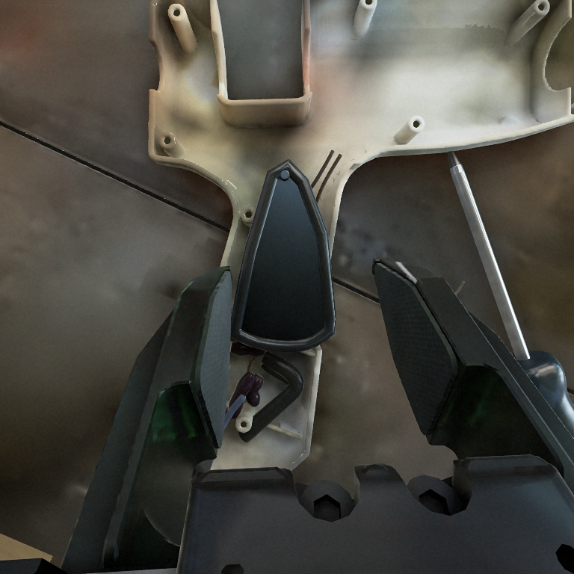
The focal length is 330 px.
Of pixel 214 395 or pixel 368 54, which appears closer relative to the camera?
pixel 214 395

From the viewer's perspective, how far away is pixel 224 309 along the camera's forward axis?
3.59 inches

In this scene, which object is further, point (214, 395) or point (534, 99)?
point (534, 99)

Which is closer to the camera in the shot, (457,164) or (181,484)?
(181,484)

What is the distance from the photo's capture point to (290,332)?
0.359 ft

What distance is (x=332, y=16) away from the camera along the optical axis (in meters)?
0.116

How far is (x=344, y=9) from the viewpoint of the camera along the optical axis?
11.4 centimetres

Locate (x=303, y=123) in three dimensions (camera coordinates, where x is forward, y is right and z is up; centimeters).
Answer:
(12.5, 0.6, 6.1)

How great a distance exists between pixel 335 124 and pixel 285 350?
0.086 m

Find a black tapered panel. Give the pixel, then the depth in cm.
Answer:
[296, 311], 10.9 cm

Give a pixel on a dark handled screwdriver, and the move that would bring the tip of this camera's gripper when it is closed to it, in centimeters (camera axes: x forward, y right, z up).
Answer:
(544, 365), offset (0.3, 8.1, -3.2)

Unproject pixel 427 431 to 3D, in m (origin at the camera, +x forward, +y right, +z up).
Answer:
(0.074, 0.031, -0.032)

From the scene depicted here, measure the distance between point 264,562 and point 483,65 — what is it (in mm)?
165

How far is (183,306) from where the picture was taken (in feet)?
0.242

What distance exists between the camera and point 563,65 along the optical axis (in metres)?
0.126

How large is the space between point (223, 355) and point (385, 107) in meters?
0.109

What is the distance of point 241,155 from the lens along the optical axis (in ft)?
0.399

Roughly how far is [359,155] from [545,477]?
111 millimetres

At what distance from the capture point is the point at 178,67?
0.402 feet
